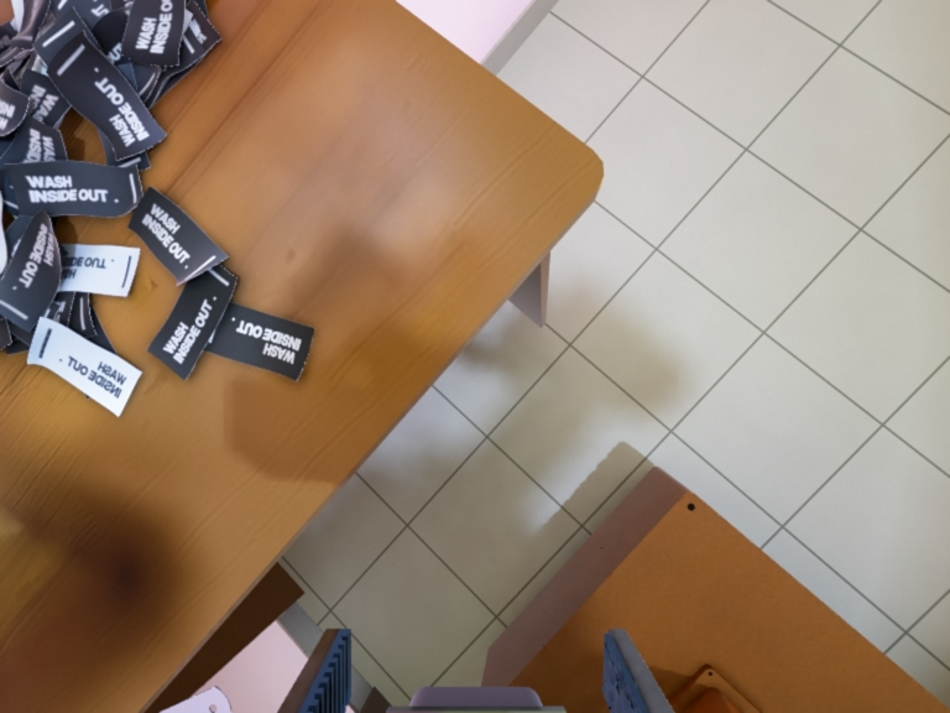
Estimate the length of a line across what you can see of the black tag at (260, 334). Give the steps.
Real span ≈ 3.9 cm
Endpoints: (251, 365), (267, 314)
Apparent span = √((267 − 251)² + (365 − 314)²) = 53 px
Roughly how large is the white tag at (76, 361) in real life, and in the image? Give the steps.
Real span ≈ 8.4 cm
Endpoints: (33, 336), (131, 394)
Apparent span = √((131 − 33)² + (394 − 336)²) = 114 px
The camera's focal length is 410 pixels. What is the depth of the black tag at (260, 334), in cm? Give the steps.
Depth = focal length × real span / apparent span = 410 × 3.9 / 53 = 30.2 cm
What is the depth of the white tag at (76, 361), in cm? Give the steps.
Depth = focal length × real span / apparent span = 410 × 8.4 / 114 = 30.2 cm
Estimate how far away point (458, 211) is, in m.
0.284
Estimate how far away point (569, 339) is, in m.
0.993
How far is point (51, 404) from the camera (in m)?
0.329
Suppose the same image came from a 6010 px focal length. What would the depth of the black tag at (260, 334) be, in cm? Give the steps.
Depth = focal length × real span / apparent span = 6010 × 3.9 / 53 = 442.2 cm
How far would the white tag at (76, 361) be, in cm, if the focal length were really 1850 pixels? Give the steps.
Depth = focal length × real span / apparent span = 1850 × 8.4 / 114 = 136.3 cm
